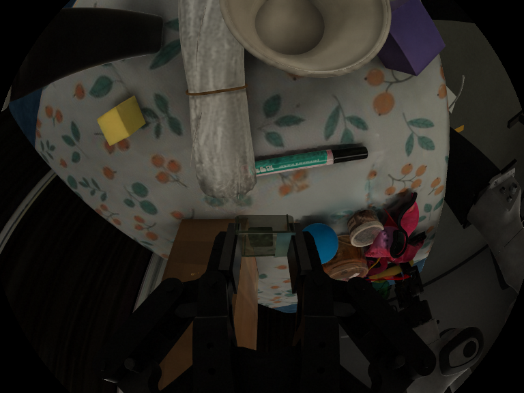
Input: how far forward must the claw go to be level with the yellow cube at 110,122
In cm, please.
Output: 7.3
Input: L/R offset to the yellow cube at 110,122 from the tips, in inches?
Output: left 6.0
